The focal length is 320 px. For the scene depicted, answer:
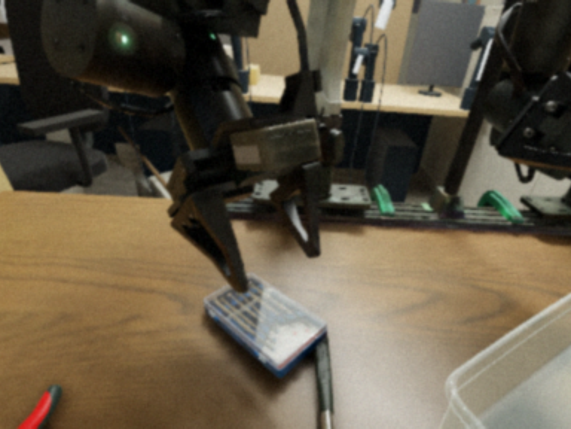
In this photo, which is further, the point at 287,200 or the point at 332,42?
the point at 332,42

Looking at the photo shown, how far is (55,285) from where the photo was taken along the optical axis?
0.410 metres

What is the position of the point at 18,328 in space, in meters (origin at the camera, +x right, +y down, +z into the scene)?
(-0.276, 0.118, 0.355)

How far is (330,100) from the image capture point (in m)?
0.436

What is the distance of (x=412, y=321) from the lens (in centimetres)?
36.9

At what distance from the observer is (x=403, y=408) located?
0.928 feet

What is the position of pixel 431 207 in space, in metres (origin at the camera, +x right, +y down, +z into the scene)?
(0.280, -0.013, 0.586)

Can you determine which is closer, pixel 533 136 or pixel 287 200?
pixel 533 136

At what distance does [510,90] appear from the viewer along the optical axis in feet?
1.022

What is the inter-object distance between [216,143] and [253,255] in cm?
26.7

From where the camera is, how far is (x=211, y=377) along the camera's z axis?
1.013ft

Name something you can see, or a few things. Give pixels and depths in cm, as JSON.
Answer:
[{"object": "hammer", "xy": [324, 358], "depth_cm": 31.2}, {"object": "red handled pliers", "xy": [55, 392], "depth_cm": 28.4}]

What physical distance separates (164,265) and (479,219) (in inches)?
20.74

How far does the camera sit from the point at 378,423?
272mm

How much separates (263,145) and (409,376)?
0.277 m

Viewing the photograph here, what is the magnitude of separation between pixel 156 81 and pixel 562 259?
61.5 cm

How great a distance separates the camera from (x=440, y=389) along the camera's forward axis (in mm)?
298

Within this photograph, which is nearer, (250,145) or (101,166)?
(250,145)
